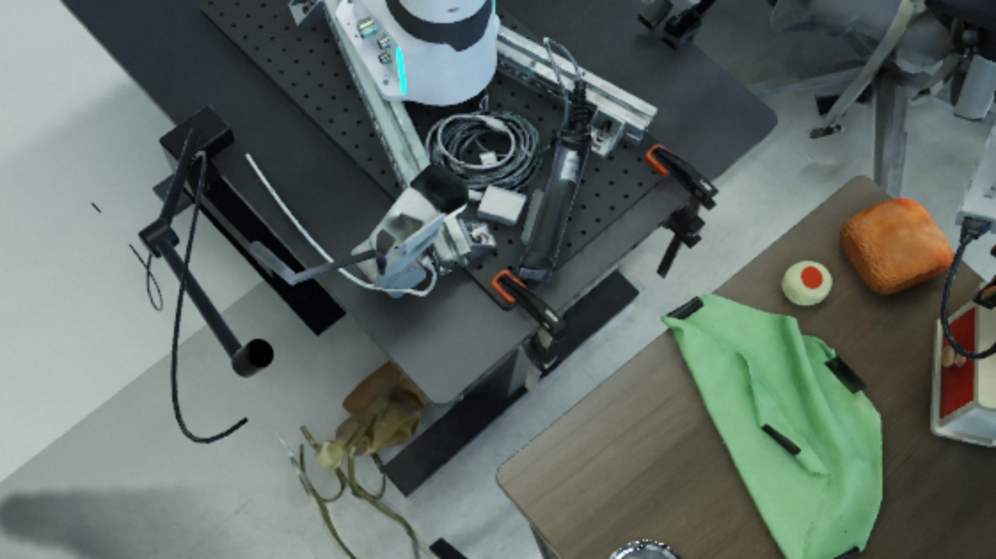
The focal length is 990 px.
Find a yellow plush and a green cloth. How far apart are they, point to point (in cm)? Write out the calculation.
Yellow plush: at (799, 277), depth ≈ 117.5 cm
Green cloth: at (762, 393), depth ≈ 114.2 cm
Difference across the image ≈ 14.6 cm
Depth difference = 117.5 − 114.2 = 3.3 cm
Straight-line distance = √(difference across the image² + depth difference²) = √(14.6² + 3.3²) = 15.0 cm
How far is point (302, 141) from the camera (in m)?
1.274
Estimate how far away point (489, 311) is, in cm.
118.5
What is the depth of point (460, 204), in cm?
107.9
